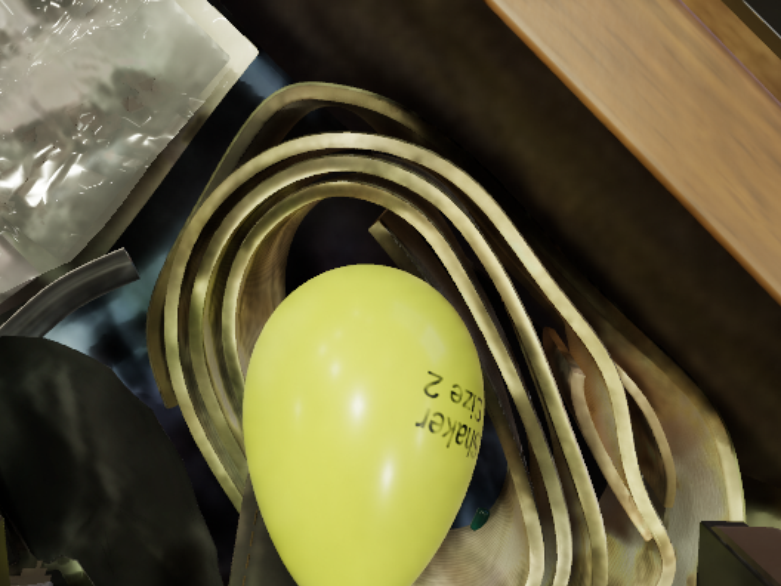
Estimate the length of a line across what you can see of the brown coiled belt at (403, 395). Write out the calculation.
True size ~ 9.8 cm
Endpoints: (161, 395), (708, 395)
Size in the image = 708 - 161 = 547 px
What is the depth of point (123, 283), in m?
0.17
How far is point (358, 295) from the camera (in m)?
0.13
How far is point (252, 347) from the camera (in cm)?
17.2
